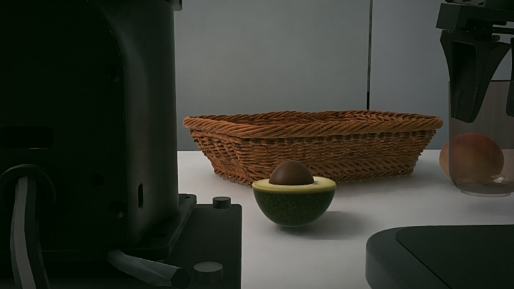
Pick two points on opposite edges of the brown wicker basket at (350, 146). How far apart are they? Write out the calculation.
Physical size ≈ 27.6 cm
Edge pixels: (202, 152), (430, 140)
Apparent size = √((430 - 202)² + (152 - 140)²) = 228 px
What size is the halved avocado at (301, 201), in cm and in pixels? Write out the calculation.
Physical size ≈ 5.7 cm
Edge pixels: (263, 179), (323, 213)
Apparent size = √((323 - 263)² + (213 - 179)²) = 69 px
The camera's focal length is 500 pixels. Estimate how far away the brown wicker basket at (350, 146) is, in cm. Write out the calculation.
Distance = focal length × physical size / apparent size = 500 × 27.6 / 228 = 60.5 cm
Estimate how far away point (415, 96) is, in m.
1.012
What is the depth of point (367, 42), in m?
1.006
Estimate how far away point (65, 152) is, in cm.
14.8
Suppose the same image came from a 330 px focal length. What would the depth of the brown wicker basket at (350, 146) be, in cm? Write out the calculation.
Distance = focal length × physical size / apparent size = 330 × 27.6 / 228 = 39.9 cm
